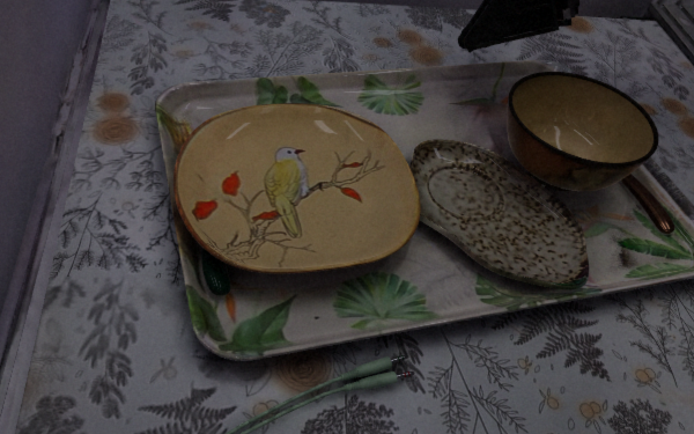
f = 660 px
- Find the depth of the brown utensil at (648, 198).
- 61 cm
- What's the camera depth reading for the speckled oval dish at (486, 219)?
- 56 cm
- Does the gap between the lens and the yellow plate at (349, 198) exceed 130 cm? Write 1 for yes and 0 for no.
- 0
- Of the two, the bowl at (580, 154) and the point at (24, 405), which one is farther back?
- The bowl at (580, 154)
